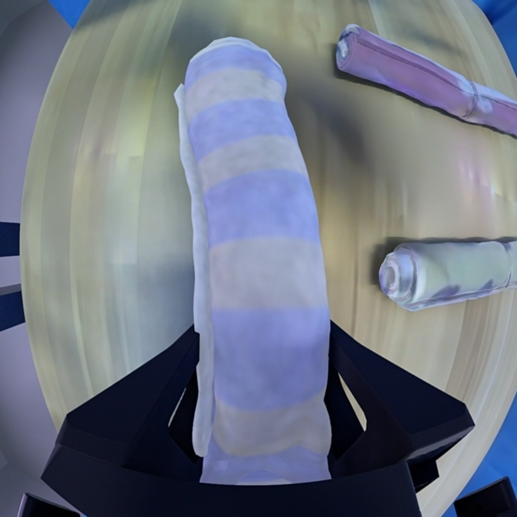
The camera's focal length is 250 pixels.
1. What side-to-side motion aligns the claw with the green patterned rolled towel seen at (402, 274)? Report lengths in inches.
3.3 inches to the right
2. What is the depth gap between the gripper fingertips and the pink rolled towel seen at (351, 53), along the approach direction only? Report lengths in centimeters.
9.7 centimeters
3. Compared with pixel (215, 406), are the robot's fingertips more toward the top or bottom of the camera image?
top
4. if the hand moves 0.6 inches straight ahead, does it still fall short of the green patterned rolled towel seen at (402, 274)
yes
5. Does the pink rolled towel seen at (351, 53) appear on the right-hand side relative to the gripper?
yes
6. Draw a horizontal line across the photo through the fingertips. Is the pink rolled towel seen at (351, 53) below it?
no
